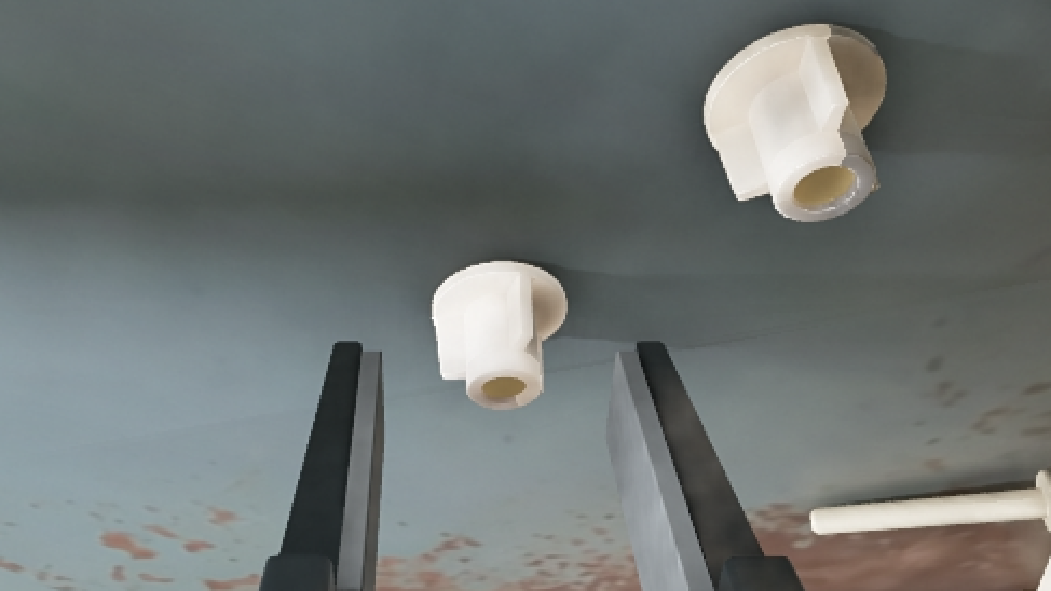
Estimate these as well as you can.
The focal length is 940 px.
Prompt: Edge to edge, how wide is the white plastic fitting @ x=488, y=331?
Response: 2.1cm.

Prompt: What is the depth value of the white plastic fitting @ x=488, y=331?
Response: 15.7cm.

